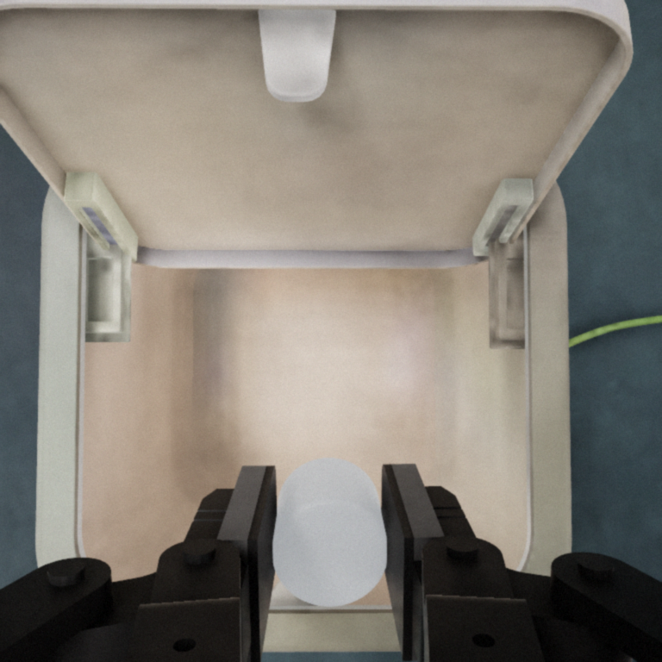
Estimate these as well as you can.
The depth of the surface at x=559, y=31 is 121 mm.
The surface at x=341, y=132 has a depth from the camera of 151 mm.
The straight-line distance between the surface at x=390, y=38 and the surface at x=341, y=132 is 31 mm.
